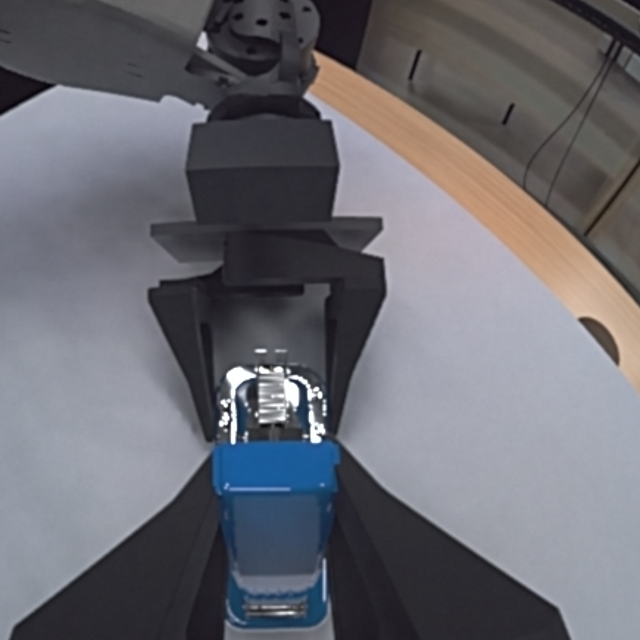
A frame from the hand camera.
From where the picture was taken, the blue stapler located at (x=271, y=581) is about 10.5 centimetres away.
Of the spot at pixel (x=174, y=86) and the spot at pixel (x=427, y=228), the camera is closer to the spot at pixel (x=174, y=86).
From where the picture was taken, the spot at pixel (x=18, y=33) is about 14.0 centimetres away.
Judging by eye, the spot at pixel (x=62, y=375) is 22.0 centimetres from the camera.
Looking at the spot at pixel (x=19, y=178) and the spot at pixel (x=46, y=524), what sits nearer the lens is the spot at pixel (x=46, y=524).
